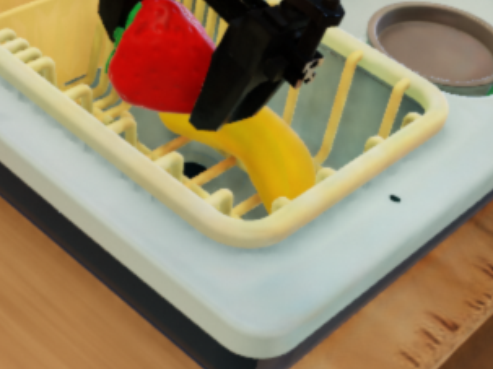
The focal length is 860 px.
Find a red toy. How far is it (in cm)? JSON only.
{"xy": [157, 28], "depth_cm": 29.5}
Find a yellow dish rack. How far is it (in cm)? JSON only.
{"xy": [44, 18], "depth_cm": 36.2}
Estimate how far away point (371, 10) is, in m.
0.513
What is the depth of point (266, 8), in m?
0.270
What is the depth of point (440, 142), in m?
0.340
